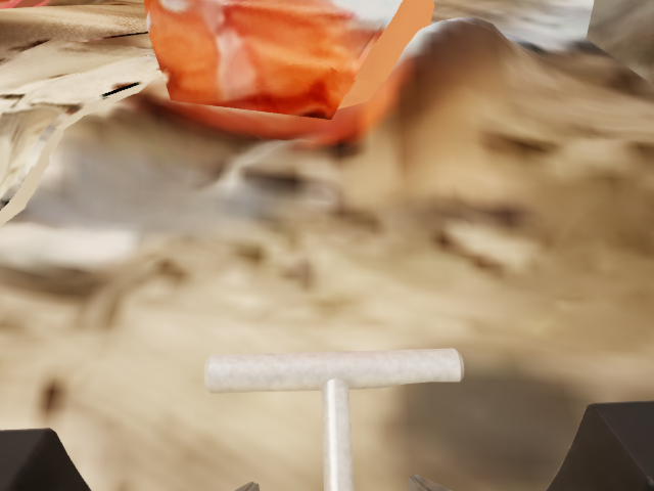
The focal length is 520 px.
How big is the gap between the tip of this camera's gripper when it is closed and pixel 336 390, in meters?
0.049

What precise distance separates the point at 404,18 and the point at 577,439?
0.257 meters

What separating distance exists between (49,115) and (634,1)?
337mm

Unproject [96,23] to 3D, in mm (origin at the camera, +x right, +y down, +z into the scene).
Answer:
(-152, -147, 346)

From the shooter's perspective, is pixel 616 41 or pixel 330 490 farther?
pixel 616 41

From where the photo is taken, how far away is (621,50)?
12.57 inches

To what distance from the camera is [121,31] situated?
1.150 feet

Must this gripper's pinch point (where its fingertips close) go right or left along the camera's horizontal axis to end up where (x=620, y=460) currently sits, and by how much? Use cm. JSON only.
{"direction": "right", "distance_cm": 2.3}

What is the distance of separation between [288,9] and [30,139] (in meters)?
0.142

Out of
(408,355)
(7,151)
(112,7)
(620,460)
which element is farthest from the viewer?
(112,7)

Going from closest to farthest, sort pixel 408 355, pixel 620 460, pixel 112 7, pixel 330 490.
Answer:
pixel 620 460 → pixel 330 490 → pixel 408 355 → pixel 112 7

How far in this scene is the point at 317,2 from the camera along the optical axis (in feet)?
0.877

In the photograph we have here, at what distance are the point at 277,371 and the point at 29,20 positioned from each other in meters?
0.282

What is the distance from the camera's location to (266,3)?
26.9 centimetres

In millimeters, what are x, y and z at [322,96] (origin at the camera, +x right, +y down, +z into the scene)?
(-2, -76, 268)

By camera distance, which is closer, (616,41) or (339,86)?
(339,86)

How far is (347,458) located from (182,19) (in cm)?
23.7

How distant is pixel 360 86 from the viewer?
0.890 feet

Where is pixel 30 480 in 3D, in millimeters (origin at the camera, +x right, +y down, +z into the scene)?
(-26, 21, 46)

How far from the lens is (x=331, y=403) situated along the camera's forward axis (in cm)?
19.5

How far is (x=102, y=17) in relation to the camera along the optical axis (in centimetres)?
35.2

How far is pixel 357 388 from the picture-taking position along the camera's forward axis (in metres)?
0.203

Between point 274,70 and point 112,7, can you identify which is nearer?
point 274,70

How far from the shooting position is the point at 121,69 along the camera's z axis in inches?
11.32

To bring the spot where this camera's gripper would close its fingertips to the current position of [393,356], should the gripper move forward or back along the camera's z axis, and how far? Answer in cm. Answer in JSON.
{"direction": "forward", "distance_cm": 5.2}

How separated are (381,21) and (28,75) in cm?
19.8

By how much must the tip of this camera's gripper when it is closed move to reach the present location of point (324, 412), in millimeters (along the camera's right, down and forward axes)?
(-3, -9, 43)
